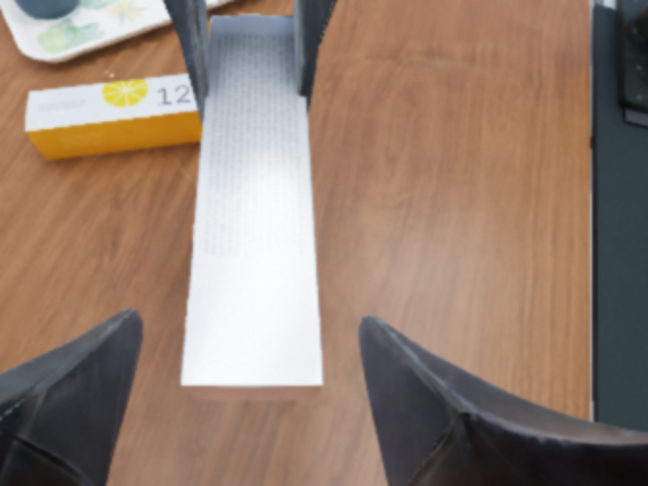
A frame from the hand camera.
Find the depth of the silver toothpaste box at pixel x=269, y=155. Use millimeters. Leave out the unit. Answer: 162
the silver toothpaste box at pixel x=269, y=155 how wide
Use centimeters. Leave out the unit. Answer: 4
